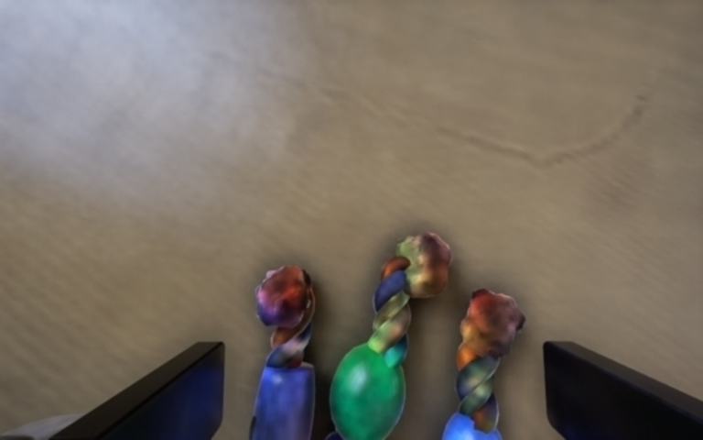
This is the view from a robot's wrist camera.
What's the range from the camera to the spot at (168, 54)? 0.094 m.
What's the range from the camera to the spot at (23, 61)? 0.094 m.
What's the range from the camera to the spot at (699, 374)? 0.086 m.
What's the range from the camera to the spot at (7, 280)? 0.088 m.
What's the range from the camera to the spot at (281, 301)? 0.077 m.
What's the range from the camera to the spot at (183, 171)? 0.091 m.
